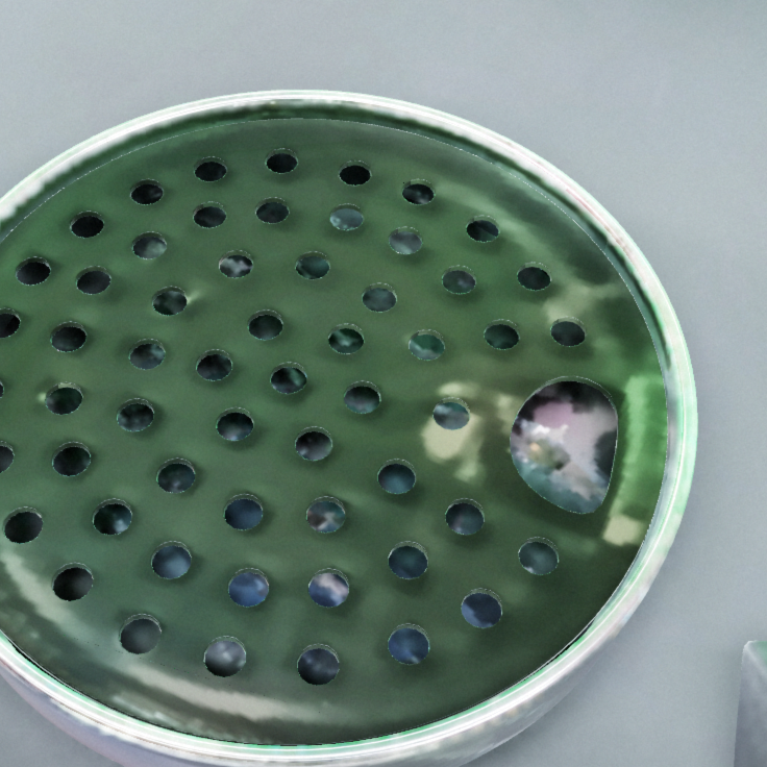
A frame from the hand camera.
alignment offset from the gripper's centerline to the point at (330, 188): Right: 0.1 inches, up: 2.1 inches.
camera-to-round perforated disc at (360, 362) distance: 5.7 inches.
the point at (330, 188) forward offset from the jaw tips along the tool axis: 1.4 inches.
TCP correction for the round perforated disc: Right: 0.3 inches, up: 1.3 inches.
